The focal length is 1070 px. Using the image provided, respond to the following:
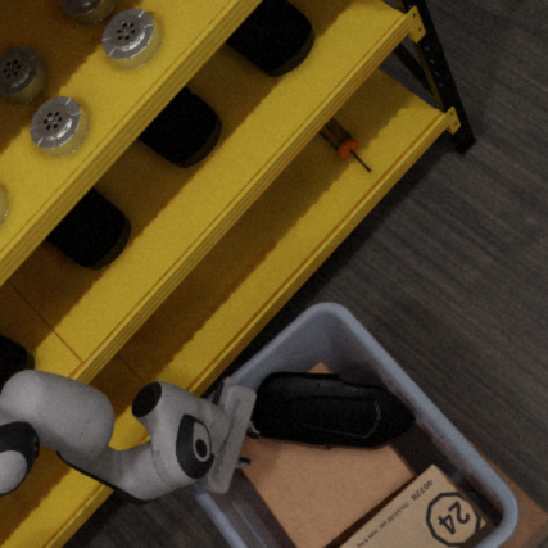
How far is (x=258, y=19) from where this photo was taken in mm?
2219

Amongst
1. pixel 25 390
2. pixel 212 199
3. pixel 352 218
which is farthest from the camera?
pixel 352 218

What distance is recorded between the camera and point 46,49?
1.839 metres

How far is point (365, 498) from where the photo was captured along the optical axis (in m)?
2.010

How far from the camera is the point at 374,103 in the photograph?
254.9cm

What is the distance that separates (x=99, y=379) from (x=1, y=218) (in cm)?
87.5

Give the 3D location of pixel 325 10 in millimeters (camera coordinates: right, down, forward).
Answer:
(104, -530, 2178)

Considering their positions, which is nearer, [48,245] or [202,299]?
[48,245]

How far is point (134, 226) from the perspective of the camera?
84.89 inches

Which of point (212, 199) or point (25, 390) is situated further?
point (212, 199)

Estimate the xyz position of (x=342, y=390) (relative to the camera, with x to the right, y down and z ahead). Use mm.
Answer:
(134, 230, 2096)

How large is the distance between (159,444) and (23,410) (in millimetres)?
311

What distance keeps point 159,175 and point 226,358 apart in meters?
0.506

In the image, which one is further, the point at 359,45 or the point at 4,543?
the point at 4,543

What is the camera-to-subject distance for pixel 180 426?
178.1 centimetres

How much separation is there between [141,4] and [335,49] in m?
0.481

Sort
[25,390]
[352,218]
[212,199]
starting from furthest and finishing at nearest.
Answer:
[352,218] → [212,199] → [25,390]

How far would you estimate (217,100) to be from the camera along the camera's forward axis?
2.192 metres

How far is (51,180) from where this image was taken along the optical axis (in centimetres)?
174.0

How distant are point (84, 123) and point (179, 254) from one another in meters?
0.437

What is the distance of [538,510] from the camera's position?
84.66 inches

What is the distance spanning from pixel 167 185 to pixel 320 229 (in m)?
0.460

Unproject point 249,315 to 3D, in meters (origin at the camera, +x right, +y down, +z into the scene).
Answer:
(-0.056, 0.095, 2.468)
